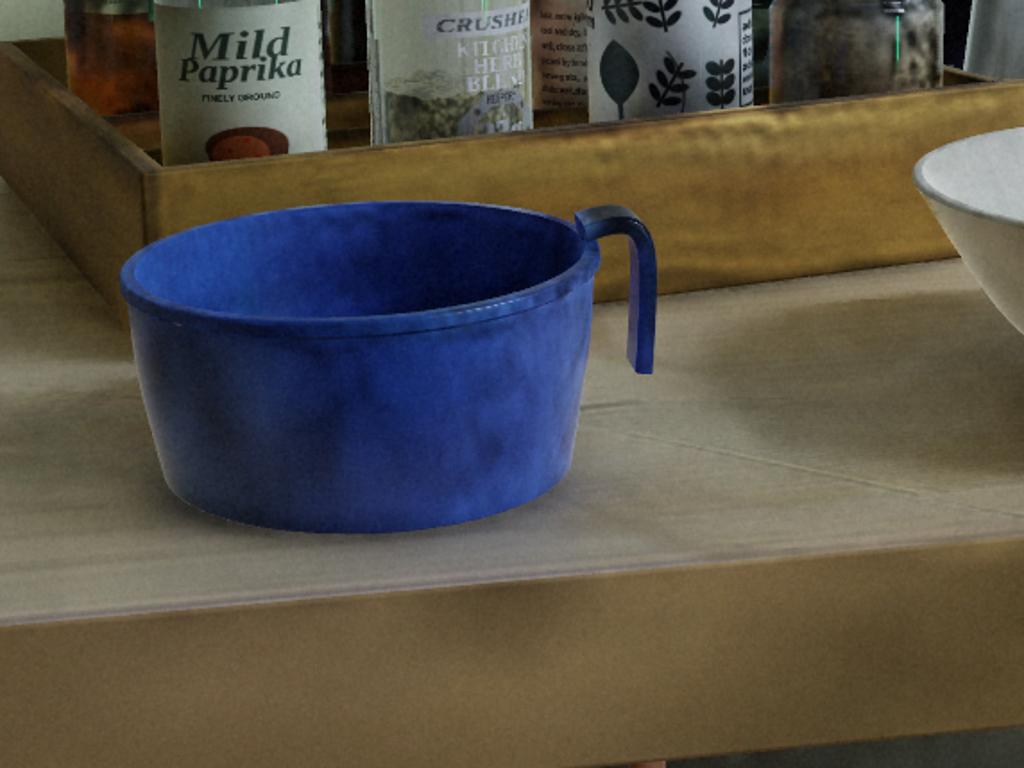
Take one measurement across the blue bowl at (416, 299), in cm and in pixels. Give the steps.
Physical size ~ 11.6 cm
Edges: (139, 379), (653, 352)
Apparent size = sqrt((653 - 139)**2 + (379 - 352)**2) = 515 px
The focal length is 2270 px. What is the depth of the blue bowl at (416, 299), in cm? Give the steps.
Distance = focal length * physical size / apparent size = 2270 * 11.6 / 515 = 51.1 cm
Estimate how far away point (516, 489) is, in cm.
48.5
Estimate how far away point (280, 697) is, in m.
0.45
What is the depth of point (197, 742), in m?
0.45
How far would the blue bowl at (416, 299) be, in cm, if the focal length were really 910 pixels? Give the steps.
Distance = focal length * physical size / apparent size = 910 * 11.6 / 515 = 20.5 cm
